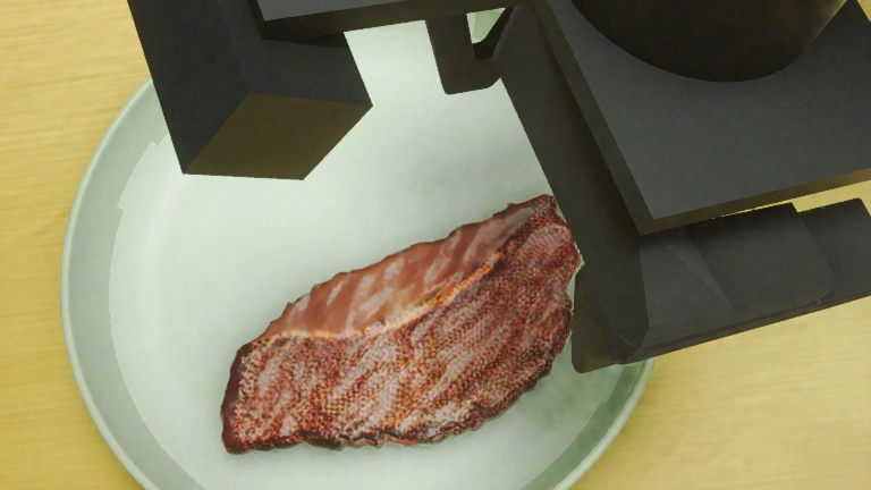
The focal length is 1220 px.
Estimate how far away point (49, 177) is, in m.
0.468
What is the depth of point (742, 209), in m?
0.215
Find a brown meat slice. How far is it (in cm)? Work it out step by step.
Position in the image: (462, 319)
Edge pixels: (222, 426), (570, 285)
Span in pixels = √((570 - 222)² + (426 - 285)²) = 375 px
Actual span ≈ 12.7 cm
Distance from the camera = focal length · actual span / span in pixels = 1220 · 12.7 / 375 = 41.3 cm
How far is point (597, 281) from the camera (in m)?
0.227
